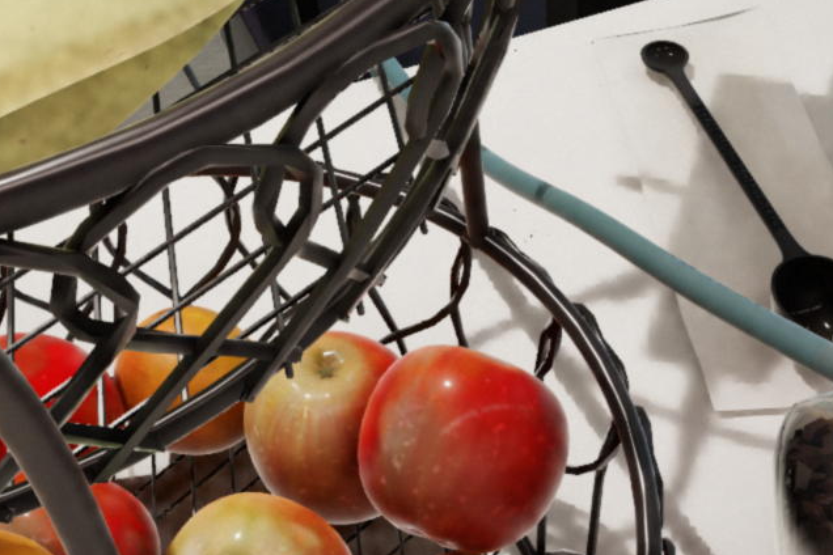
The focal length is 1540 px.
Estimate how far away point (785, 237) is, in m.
0.60
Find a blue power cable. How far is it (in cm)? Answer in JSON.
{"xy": [660, 262], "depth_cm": 42.9}
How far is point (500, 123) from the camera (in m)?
0.69
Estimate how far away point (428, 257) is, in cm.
63.7
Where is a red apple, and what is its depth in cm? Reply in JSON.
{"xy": [462, 431], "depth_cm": 44.8}
